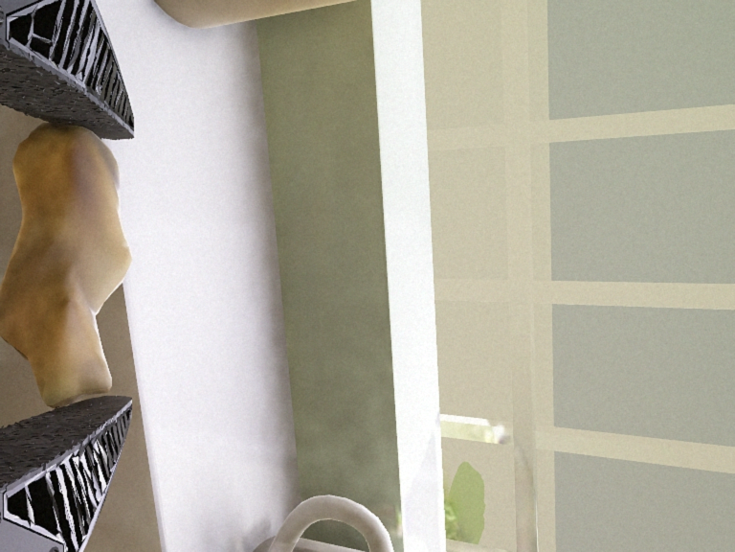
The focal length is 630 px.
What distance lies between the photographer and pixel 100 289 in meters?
0.178

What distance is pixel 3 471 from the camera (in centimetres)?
12.5

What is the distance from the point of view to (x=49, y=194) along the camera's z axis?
0.526 ft

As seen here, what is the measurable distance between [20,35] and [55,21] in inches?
0.44

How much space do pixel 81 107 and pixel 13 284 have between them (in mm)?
46

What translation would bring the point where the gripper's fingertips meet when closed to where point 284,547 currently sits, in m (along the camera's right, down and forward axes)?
(0.035, 0.125, 0.091)

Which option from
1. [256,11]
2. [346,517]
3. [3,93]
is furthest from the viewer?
[346,517]

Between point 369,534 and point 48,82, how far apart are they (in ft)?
0.679

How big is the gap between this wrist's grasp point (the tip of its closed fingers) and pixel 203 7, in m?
0.106

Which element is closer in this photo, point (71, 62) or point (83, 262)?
point (71, 62)

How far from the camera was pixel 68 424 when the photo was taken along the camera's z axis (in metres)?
0.156

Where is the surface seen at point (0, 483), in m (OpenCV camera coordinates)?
(-0.069, 0.039, 0.119)

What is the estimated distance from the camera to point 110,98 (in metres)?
0.160

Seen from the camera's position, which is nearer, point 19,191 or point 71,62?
point 71,62

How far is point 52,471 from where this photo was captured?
0.438 ft

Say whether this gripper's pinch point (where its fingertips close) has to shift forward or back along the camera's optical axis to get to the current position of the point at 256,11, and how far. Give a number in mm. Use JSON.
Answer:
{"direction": "forward", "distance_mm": 41}

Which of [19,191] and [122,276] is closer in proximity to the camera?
[19,191]

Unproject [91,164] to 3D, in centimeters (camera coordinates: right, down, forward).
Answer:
(-7.3, -2.9, 16.7)

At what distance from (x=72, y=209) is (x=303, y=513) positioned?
173 millimetres

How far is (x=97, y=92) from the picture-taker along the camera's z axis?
0.150m

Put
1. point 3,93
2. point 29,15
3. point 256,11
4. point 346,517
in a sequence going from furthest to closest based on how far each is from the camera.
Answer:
point 346,517, point 256,11, point 3,93, point 29,15

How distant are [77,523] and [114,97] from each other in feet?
0.338

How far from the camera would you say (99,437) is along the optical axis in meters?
0.154

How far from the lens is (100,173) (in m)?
0.171

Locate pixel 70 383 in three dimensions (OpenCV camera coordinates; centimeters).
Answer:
(-7.9, 2.9, 16.9)

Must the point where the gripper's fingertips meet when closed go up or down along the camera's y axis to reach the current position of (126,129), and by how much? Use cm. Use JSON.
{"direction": "up", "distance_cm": 3.8}
